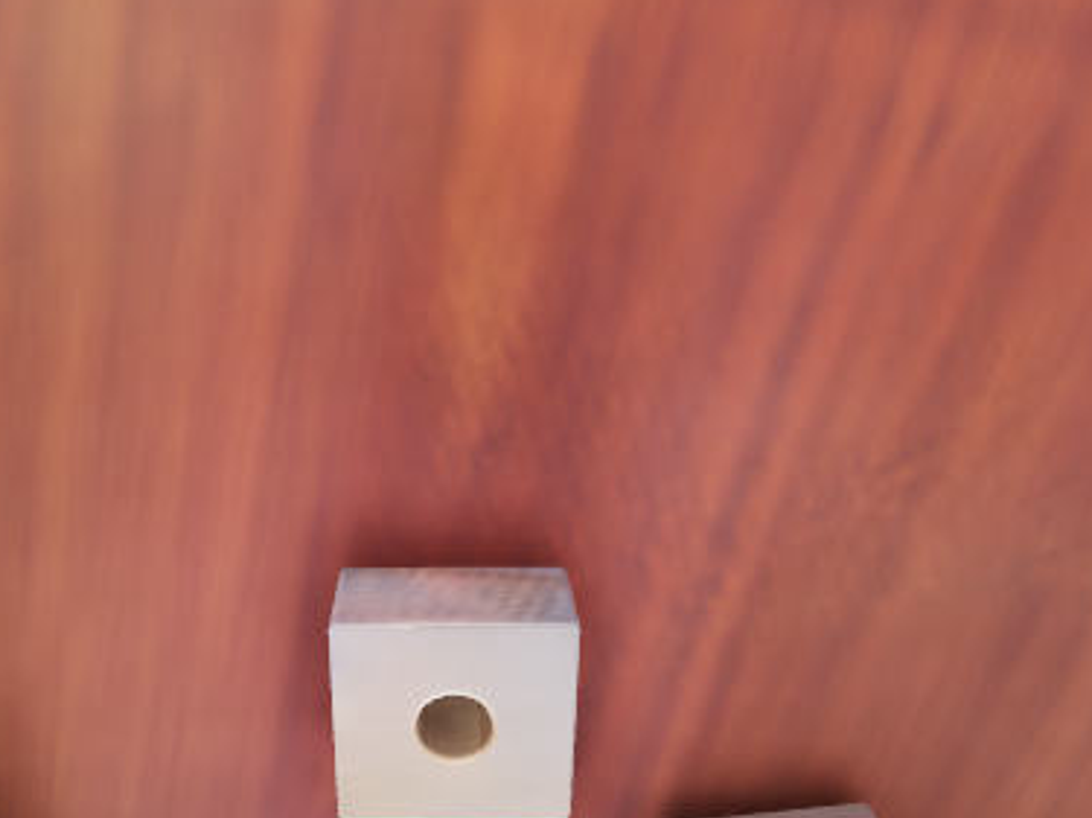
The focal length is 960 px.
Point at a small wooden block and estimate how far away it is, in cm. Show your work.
Pixel: (412, 688)
Endpoints: (332, 694), (576, 694)
Size in pixels = 576 − 332 = 244 px
Physical size ≈ 2.9 cm
Distance from the camera = focal length × physical size / size in pixels = 960 × 2.9 / 244 = 11.4 cm
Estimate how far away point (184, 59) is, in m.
0.103
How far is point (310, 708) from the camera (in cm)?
13.3
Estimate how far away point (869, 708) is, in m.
0.134
